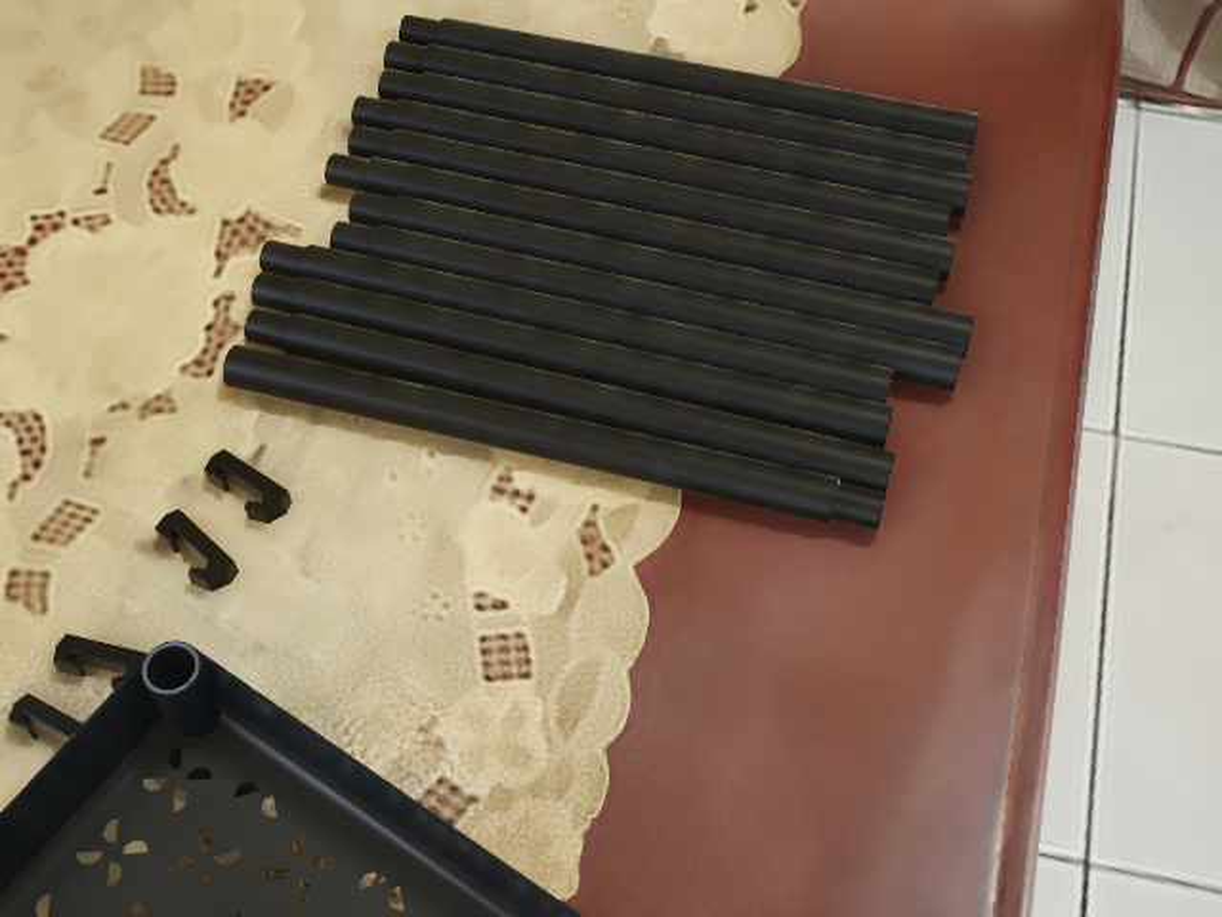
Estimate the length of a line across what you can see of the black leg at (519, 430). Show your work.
True size ≈ 24.7 cm
Edge pixels: (223, 365), (882, 511)
Size in pixels = √((882 − 223)² + (511 − 365)²) = 675 px
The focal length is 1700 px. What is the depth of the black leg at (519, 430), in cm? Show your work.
Distance = focal length × true size / size in pixels = 1700 × 24.7 / 675 = 62.2 cm
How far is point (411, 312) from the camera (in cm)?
64.2
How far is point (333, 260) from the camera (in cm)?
65.7
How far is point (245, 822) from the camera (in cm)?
52.0
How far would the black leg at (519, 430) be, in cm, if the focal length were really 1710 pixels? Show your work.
Distance = focal length × true size / size in pixels = 1710 × 24.7 / 675 = 62.6 cm
